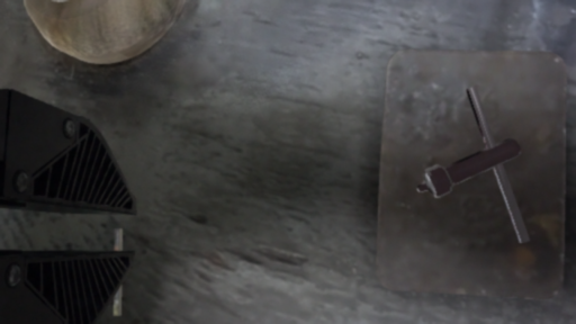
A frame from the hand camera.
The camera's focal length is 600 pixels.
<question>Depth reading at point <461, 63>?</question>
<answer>It's about 21.2 cm away.</answer>
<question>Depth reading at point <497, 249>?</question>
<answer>It's about 20.2 cm away.</answer>
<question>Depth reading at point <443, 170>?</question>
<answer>It's about 19.7 cm away.</answer>
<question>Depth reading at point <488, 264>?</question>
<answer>It's about 20.1 cm away.</answer>
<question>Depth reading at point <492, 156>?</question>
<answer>It's about 19.7 cm away.</answer>
